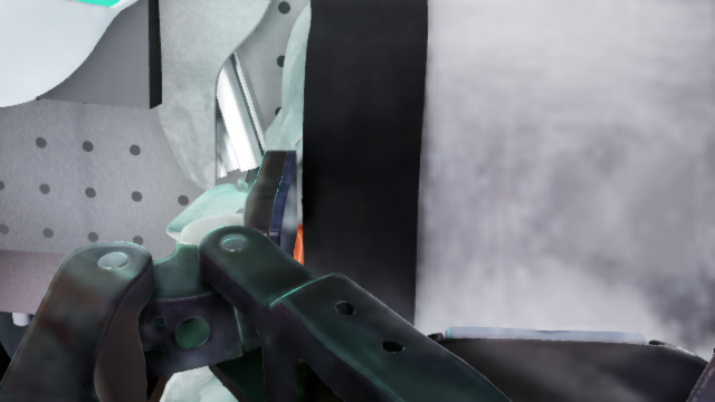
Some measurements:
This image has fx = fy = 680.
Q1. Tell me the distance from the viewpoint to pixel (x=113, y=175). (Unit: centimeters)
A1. 35.7 cm

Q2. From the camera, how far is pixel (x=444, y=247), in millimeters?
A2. 141 mm

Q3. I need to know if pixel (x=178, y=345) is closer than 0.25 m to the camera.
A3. yes

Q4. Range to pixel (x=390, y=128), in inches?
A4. 5.5 in

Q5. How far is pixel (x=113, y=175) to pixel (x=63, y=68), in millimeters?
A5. 82 mm

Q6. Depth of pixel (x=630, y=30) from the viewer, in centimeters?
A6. 11.8 cm

